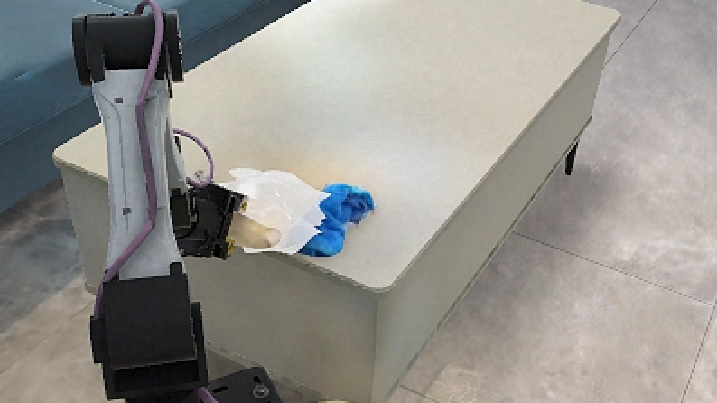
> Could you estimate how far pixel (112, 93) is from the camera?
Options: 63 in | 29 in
29 in
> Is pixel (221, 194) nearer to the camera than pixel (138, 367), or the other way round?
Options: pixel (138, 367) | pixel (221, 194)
pixel (138, 367)
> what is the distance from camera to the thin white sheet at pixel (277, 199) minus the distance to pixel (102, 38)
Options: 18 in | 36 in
18 in
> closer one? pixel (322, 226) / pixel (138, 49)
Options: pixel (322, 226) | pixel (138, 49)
pixel (138, 49)
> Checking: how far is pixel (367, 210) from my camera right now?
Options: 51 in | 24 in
51 in
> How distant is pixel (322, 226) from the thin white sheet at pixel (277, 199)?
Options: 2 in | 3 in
3 in
